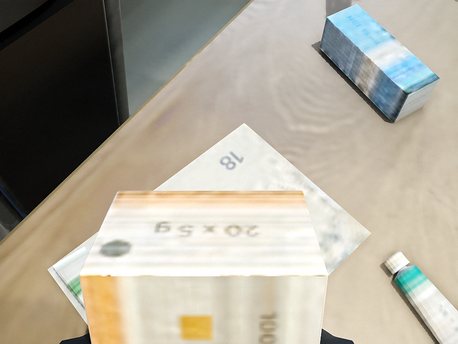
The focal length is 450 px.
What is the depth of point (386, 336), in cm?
33.6
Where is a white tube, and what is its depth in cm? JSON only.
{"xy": [443, 328], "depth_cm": 32.8}
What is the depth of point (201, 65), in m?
0.476
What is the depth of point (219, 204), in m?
0.173
